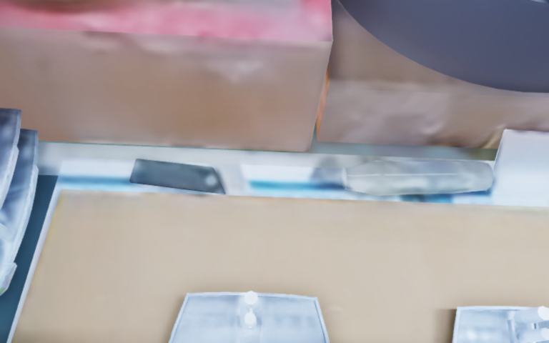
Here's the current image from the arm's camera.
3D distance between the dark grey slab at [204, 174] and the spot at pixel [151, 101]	0.05 meters.
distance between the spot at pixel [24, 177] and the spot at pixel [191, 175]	0.09 meters.
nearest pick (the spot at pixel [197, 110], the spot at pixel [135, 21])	The spot at pixel [135, 21].
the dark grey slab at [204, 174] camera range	0.23 meters.
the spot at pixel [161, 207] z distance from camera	0.22 meters.
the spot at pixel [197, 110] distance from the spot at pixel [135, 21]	0.06 meters.
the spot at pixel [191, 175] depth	0.23 meters.
